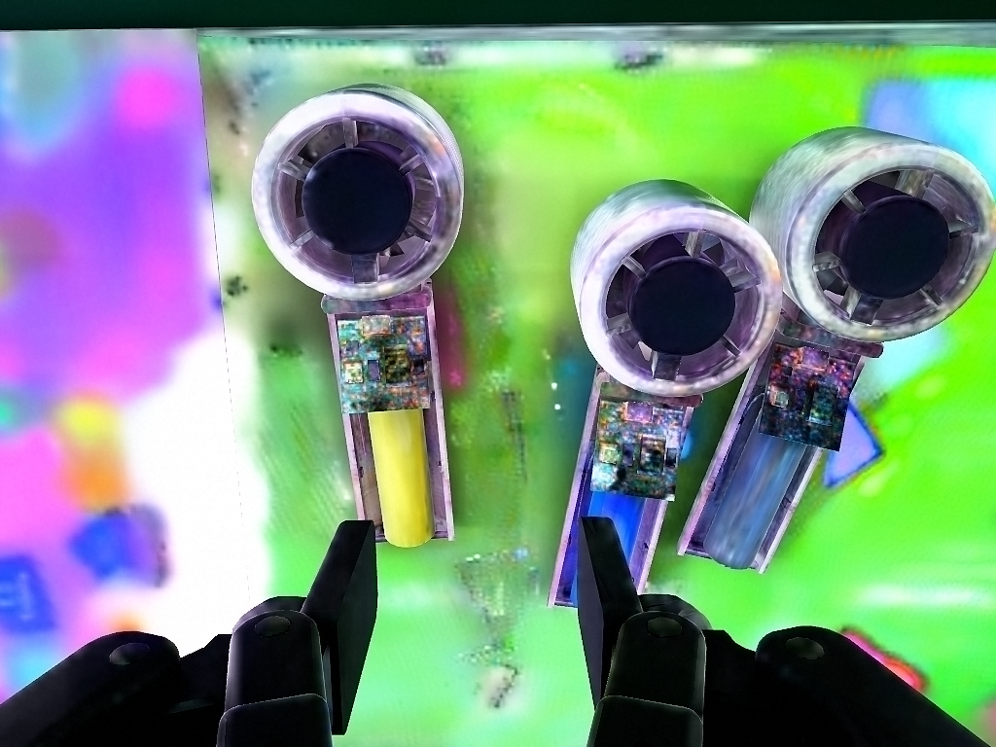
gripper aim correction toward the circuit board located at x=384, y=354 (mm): left by 32, then up by 19
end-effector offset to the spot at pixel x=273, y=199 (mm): left by 59, then up by 69, then forward by 83
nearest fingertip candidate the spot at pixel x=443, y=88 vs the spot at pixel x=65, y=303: spot at pixel x=443, y=88
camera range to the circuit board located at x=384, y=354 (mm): 256
